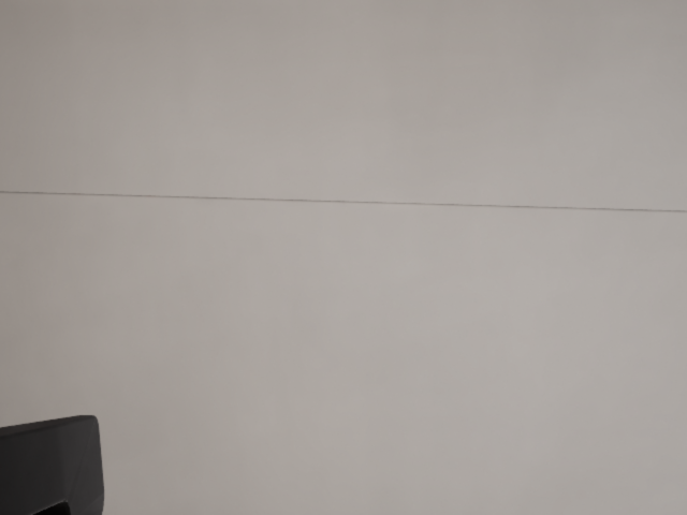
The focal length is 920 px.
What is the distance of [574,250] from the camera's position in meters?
0.40

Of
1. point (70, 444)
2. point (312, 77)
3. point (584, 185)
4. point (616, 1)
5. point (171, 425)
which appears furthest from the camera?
point (171, 425)

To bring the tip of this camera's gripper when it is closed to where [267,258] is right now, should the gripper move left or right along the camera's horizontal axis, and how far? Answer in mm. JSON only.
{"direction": "left", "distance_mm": 43}

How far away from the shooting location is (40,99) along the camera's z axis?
1.196ft

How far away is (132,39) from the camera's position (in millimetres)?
345

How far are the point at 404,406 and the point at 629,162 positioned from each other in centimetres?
17.2

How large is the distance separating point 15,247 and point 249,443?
0.530 ft

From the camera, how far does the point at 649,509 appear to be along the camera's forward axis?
50.7 cm

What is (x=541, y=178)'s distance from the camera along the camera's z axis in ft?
1.22

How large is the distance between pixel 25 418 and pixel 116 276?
122mm

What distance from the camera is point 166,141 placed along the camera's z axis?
14.69 inches

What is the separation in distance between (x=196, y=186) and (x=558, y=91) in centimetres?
15.1

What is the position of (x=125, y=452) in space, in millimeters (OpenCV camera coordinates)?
(-119, 106, 503)

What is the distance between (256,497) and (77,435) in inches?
16.37

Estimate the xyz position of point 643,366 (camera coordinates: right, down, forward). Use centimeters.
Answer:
(14.3, 5.2, 43.7)

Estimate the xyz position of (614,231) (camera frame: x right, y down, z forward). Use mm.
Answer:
(114, -11, 387)

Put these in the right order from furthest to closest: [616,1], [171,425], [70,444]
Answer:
[171,425] → [616,1] → [70,444]

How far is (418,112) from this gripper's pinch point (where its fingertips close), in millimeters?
240

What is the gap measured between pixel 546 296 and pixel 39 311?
23.7 cm

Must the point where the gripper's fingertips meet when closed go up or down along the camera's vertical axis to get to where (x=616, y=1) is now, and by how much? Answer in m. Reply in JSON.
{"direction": "up", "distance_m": 0.118}

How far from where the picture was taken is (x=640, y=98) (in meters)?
0.35

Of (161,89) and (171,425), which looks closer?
(161,89)

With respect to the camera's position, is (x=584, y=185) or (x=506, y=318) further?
(x=506, y=318)

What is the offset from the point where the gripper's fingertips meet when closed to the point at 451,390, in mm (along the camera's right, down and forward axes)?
(44, 38, 323)

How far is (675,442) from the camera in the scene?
470mm

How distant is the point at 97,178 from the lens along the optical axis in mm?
387

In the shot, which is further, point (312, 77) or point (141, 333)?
point (141, 333)
